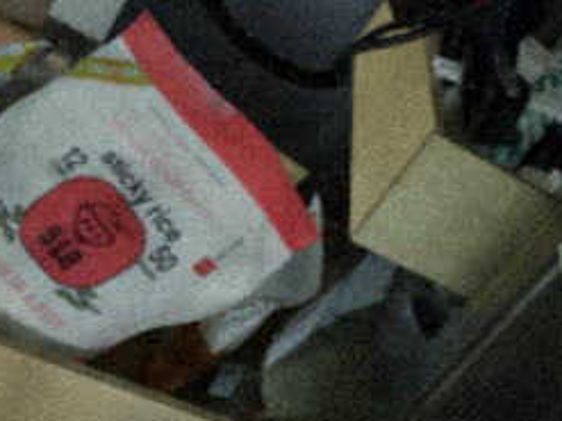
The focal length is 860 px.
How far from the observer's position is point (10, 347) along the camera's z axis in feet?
2.228

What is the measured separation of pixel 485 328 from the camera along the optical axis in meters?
0.523

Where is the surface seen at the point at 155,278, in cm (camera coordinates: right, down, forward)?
(-8.8, 4.9, 67.8)

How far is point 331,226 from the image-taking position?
3.247ft

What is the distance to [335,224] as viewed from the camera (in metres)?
0.996

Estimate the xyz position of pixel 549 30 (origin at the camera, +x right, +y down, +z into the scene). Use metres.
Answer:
(0.278, -0.187, 0.851)

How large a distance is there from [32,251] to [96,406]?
0.127 metres

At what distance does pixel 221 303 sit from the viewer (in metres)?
0.680

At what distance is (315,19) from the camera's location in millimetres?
879

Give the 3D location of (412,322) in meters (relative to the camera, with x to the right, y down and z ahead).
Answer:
(0.122, 0.102, 0.786)

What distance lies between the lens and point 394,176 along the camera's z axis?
1.884 feet

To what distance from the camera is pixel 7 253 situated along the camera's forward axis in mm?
688

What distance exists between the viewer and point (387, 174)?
58.9 cm
